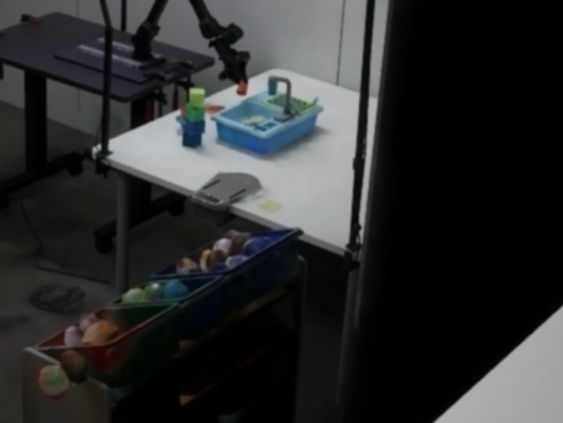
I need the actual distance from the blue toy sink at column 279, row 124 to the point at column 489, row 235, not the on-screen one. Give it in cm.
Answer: Around 92 cm, point to point.
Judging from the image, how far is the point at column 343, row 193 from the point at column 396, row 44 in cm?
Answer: Just about 91 cm.
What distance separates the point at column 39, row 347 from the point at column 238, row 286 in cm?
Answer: Straight line: 58 cm.
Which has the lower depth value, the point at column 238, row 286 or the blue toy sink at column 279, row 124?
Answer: The point at column 238, row 286 is nearer.
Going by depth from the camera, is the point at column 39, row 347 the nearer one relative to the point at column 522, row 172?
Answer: Yes
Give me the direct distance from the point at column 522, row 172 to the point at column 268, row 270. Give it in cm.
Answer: 121 cm or so.
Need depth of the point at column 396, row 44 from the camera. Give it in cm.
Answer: About 376 cm from the camera.
